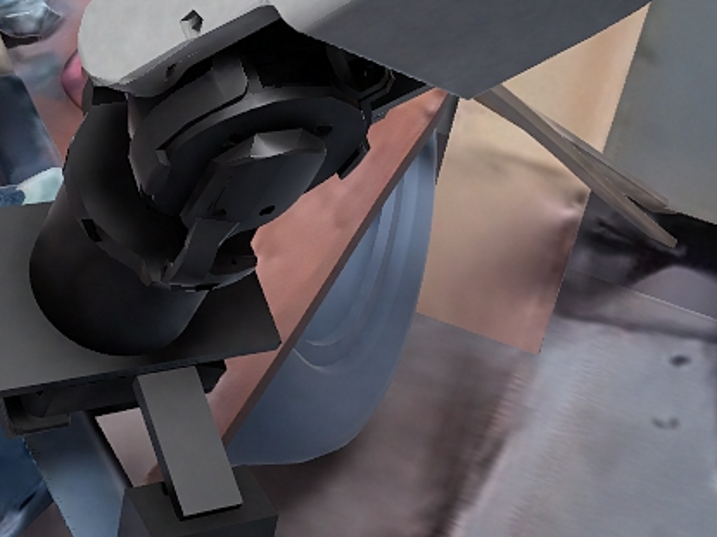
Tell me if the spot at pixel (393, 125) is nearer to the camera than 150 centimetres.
Yes.
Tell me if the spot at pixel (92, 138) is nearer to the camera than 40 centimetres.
No.
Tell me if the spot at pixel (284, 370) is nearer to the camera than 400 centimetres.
Yes.
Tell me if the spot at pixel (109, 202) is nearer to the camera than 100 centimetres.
Yes.
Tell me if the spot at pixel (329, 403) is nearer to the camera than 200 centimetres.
Yes.
